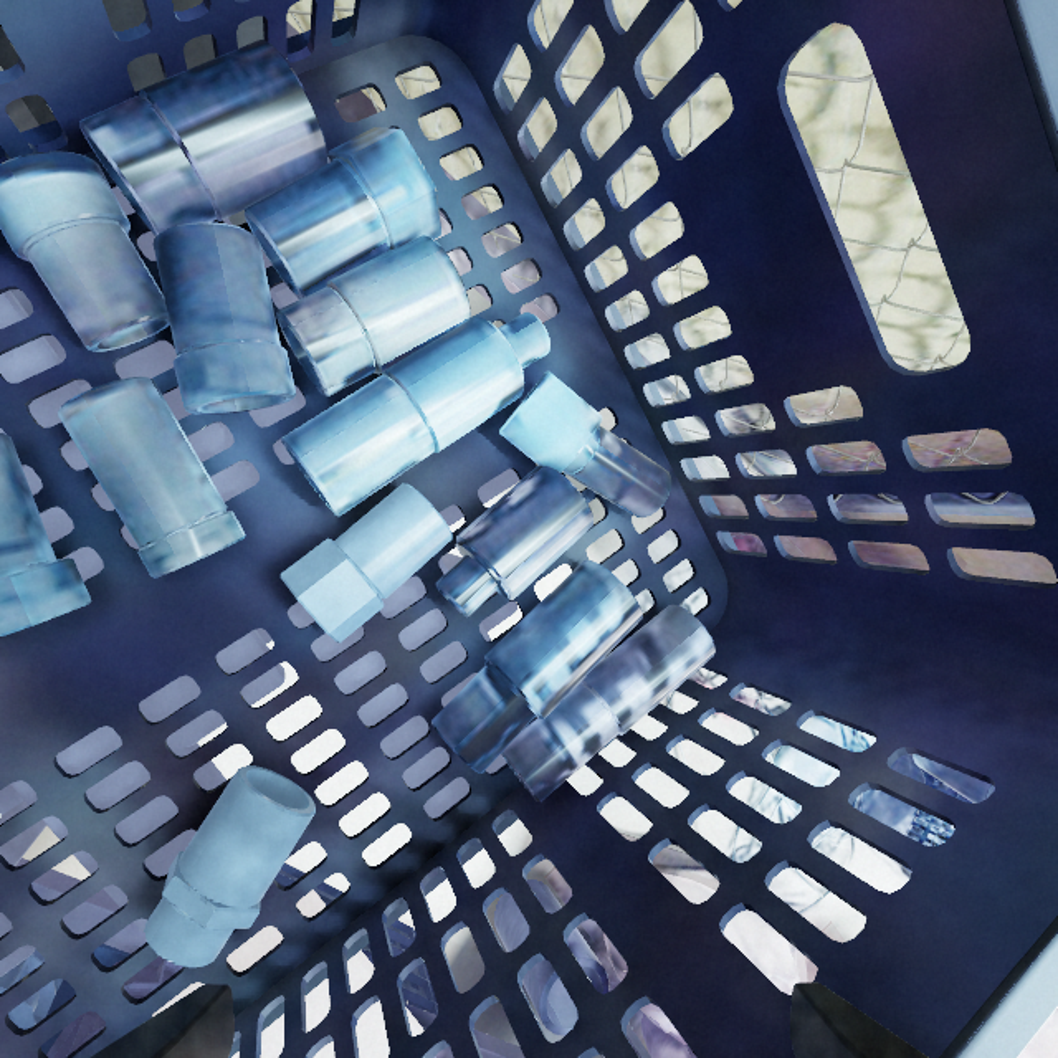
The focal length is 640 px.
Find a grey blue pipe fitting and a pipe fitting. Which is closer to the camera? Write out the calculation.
Grey blue pipe fitting: pixel (395, 552), depth ≈ 22.4 cm
Pipe fitting: pixel (185, 161), depth ≈ 19.0 cm
Compare the depths: 19.0 < 22.4
Closer: pipe fitting
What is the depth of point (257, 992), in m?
0.24
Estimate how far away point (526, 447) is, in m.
0.25
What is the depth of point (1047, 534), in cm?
16.8
